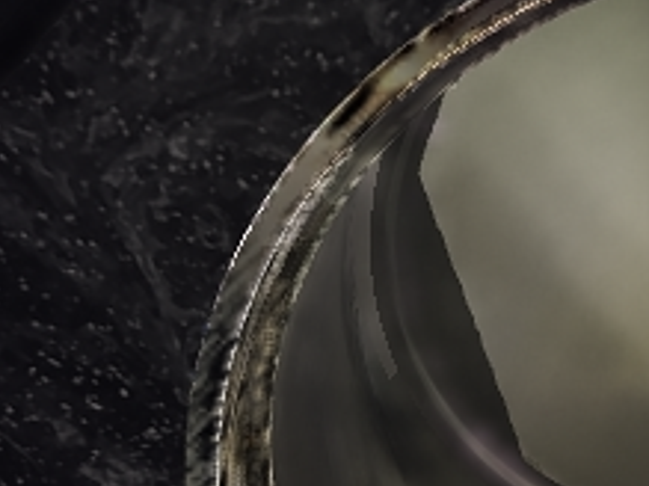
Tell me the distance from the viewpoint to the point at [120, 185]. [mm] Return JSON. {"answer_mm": 327}
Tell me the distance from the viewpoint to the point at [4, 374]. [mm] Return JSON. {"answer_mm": 349}
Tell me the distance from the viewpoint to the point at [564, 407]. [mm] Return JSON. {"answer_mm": 328}
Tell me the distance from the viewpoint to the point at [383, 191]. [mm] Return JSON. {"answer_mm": 312}
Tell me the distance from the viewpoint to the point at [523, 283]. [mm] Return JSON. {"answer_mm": 319}
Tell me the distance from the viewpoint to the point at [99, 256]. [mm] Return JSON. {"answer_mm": 334}
